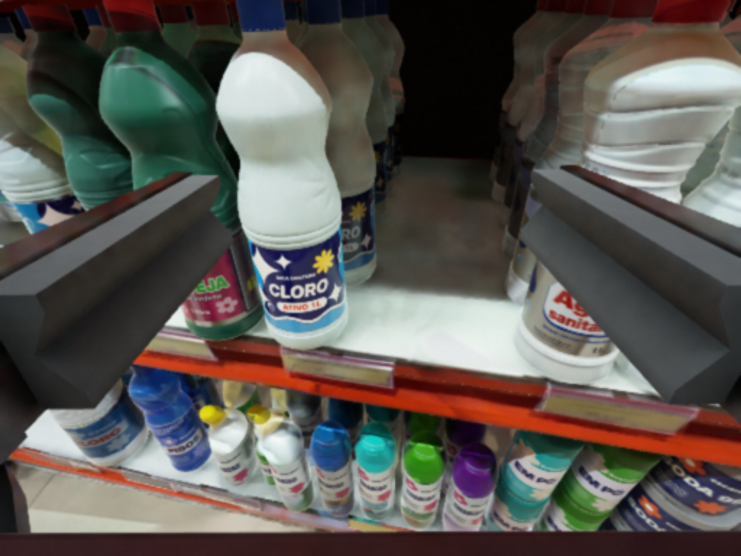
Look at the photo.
Prompt: In the left-right direction, how far is the white bleach bottle at <293, 120> from the fingers?
Response: It comes to 0.049 metres to the left.

Prompt: Which ways, and how much each, should the gripper shift so its fingertips land on the surface at <268, 233>?
Response: Move 0.074 metres to the left, 0.067 metres down and 0.132 metres forward.

Prompt: Tell me how to nudge the arm so it's aiming right at the surface at <326, 326>.
Response: 0.041 metres to the left and 0.161 metres down.

Prompt: The gripper must shift which way to line up with the surface at <737, 151>, left or right?
Response: That's right.

Prompt: How far must you still advance to be level with the white bleach bottle at <293, 120>?
Response: The white bleach bottle at <293, 120>: 0.128 metres.

